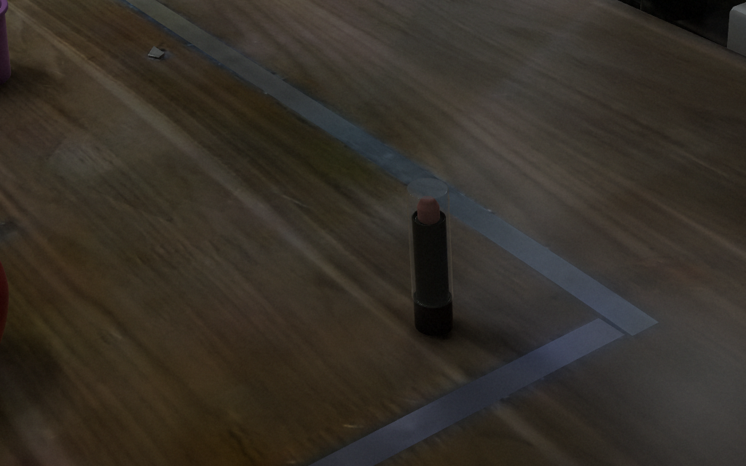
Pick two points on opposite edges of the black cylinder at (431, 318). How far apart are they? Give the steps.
True size ≈ 1.8 cm
Opposite edges: (414, 318), (452, 318)
Apparent size = 452 − 414 = 38 px
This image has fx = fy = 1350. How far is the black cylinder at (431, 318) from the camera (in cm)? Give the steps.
Distance from the camera = focal length × true size / apparent size = 1350 × 1.8 / 38 = 63.9 cm
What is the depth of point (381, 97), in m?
0.850
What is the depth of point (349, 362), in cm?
62.6
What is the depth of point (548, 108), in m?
0.826
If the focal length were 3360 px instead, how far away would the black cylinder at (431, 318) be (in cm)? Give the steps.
Distance from the camera = focal length × true size / apparent size = 3360 × 1.8 / 38 = 159.2 cm
